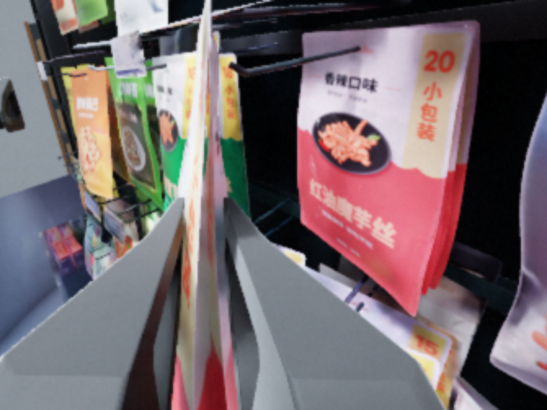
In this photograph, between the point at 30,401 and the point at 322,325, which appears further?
the point at 322,325

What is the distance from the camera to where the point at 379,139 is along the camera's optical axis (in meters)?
0.313

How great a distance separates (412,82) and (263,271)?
258mm

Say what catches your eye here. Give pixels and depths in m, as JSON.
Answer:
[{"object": "orange snack bag", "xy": [95, 85], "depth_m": 0.491}]

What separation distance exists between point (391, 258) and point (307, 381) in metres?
0.325

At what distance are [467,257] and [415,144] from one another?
0.231 m

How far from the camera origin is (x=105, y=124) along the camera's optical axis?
503 mm

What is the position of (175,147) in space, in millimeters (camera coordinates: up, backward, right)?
(75, -349, -127)

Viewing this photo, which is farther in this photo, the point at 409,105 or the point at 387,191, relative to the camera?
the point at 387,191

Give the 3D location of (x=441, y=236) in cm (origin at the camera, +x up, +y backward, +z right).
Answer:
(-1.5, -33.5, 13.5)

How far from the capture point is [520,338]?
30.8cm

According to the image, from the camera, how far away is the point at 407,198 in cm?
31.8

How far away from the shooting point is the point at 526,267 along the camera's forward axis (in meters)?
0.277

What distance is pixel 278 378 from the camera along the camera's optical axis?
52mm

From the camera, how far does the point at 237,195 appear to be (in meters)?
0.463

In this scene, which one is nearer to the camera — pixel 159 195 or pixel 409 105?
pixel 409 105

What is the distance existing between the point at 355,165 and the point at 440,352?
242 mm

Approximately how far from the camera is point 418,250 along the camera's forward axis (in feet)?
1.093
